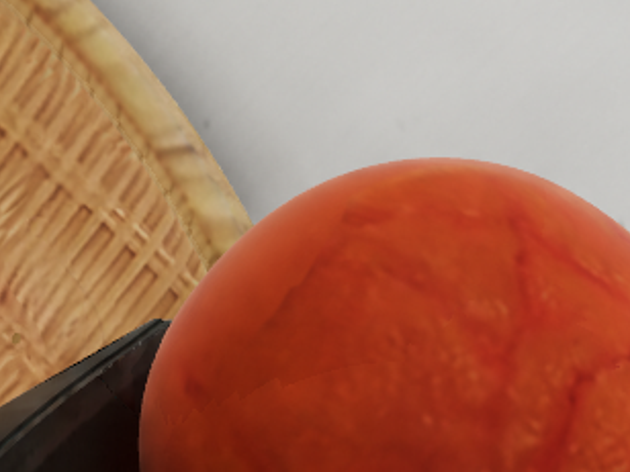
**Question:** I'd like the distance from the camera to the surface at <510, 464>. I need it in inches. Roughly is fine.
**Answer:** 4 in

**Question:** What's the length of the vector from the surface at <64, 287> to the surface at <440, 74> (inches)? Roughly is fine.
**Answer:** 4 in

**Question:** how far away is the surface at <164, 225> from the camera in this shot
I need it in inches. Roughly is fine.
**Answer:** 10 in

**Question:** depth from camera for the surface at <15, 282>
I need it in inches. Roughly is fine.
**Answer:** 10 in

